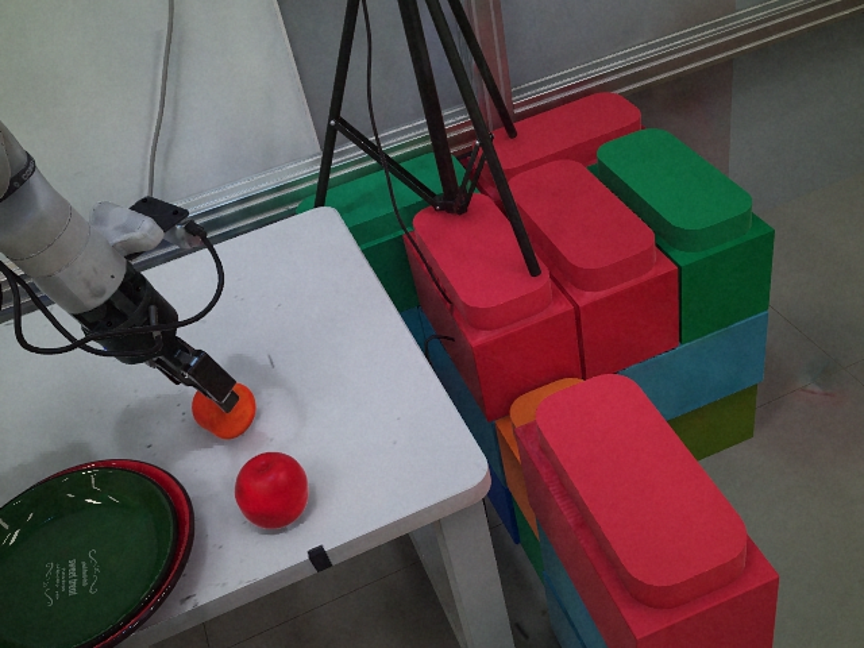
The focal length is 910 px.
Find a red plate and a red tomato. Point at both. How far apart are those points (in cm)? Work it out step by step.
Red plate: at (169, 479), depth ≈ 94.7 cm
Red tomato: at (266, 506), depth ≈ 89.2 cm
Gap across the image ≈ 11.2 cm
Depth gap = 94.7 − 89.2 = 5.5 cm
Distance = √(gap across the image² + depth gap²) = √(11.2² + 5.5²) = 12.5 cm
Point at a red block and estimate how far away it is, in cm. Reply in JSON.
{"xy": [601, 466], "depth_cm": 97.0}
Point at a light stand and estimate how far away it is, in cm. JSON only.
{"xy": [448, 201], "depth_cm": 135.8}
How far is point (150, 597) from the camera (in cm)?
84.8
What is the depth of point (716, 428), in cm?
152.0
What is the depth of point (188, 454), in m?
1.02
